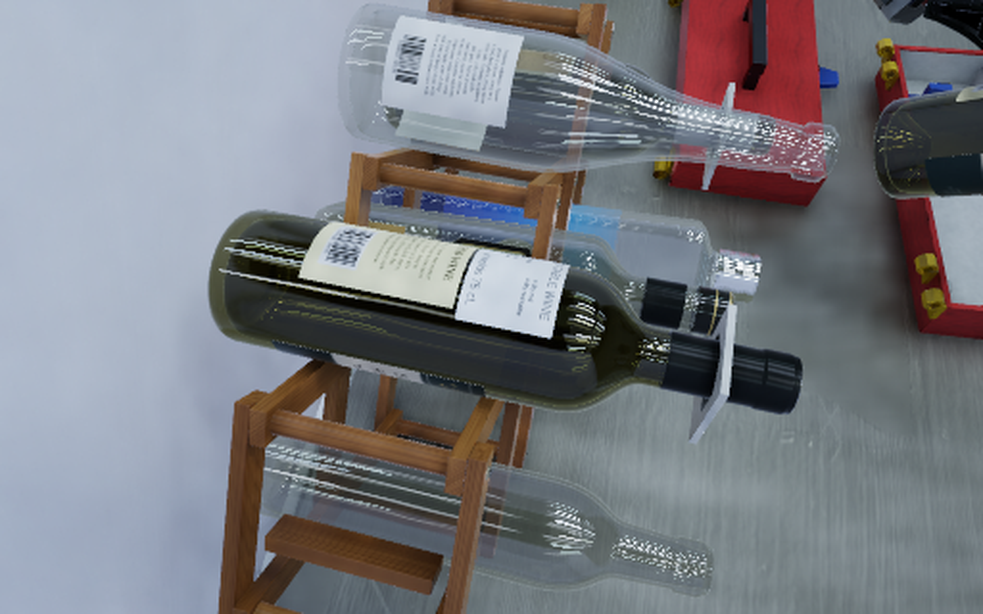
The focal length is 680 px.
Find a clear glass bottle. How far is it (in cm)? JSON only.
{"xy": [598, 102], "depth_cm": 39.2}
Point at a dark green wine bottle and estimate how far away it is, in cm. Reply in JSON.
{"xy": [306, 283], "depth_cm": 33.2}
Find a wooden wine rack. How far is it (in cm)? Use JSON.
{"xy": [290, 543], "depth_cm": 33.4}
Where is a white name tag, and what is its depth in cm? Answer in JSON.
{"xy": [699, 423], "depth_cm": 34.0}
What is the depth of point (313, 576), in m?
0.503
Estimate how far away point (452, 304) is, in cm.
32.1
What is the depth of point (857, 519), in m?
0.508
